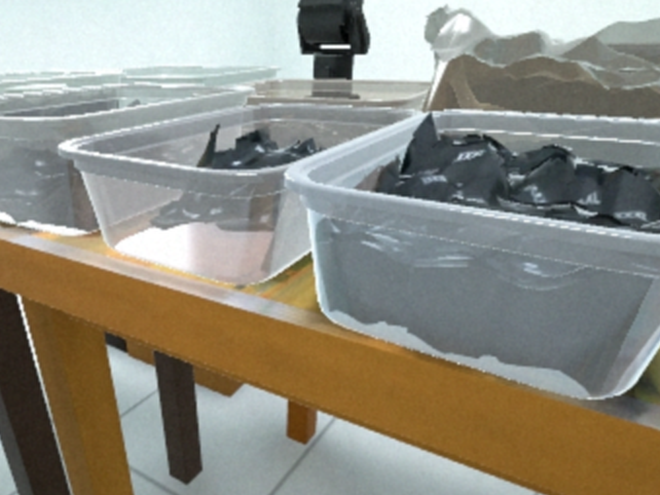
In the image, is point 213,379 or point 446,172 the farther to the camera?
point 213,379

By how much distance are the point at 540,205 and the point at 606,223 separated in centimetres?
3.5

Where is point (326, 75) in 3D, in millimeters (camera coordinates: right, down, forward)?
(-15, -231, 747)

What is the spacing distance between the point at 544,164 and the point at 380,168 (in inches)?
2.58

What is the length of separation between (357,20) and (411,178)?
56.7cm

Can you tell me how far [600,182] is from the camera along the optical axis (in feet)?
0.718

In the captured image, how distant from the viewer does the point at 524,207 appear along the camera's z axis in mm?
199

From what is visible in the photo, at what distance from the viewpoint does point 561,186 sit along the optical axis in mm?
217

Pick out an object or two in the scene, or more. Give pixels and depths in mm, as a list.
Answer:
- tub (507, 297): 129 mm

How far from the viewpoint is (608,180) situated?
21.8 cm

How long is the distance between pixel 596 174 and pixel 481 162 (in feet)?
0.139

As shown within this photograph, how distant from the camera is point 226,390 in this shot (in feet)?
2.738

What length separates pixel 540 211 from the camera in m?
0.191

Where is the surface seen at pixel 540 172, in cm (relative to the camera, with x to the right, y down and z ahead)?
(8.1, -2.7, 22.2)

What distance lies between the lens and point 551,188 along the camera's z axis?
0.215 meters

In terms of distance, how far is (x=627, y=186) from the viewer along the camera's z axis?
0.703 feet

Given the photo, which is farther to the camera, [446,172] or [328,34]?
[328,34]

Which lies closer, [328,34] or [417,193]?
[417,193]
